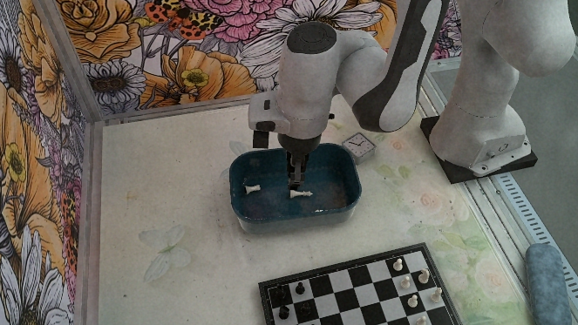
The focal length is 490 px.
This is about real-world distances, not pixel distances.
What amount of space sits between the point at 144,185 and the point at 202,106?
0.248 m

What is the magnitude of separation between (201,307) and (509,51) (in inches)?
25.86

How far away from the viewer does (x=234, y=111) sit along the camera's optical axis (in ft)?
3.762

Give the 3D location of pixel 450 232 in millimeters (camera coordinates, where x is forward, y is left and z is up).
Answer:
(940, -314, -136)

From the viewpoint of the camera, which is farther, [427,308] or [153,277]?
[153,277]

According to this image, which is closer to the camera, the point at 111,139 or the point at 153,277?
the point at 153,277

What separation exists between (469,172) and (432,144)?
0.322 ft

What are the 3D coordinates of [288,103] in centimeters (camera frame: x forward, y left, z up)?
(75.1, 0.0, 9.1)

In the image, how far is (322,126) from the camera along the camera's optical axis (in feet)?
2.594

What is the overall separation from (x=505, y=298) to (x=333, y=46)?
0.546 metres

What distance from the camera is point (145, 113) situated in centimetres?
119.4

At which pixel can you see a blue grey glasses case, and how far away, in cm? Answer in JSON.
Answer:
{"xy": [543, 261], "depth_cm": 85.4}

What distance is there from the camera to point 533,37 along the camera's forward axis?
0.701 metres

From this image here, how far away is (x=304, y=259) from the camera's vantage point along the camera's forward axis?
2.993 feet

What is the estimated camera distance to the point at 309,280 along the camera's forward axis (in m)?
0.869

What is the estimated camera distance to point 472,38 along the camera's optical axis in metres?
0.837

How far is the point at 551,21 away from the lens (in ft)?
2.263

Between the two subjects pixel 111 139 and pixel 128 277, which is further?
pixel 111 139
